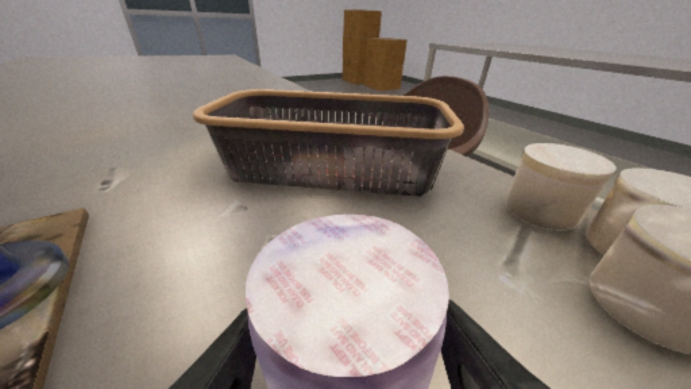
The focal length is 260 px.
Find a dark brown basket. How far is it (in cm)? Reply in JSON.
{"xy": [240, 133], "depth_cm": 26.2}
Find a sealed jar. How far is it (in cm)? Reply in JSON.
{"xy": [324, 280], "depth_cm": 8.0}
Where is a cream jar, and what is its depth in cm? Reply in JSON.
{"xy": [626, 284], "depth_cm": 15.7}
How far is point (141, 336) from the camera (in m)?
0.154
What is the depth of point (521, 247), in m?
0.222
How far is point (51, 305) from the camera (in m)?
0.161
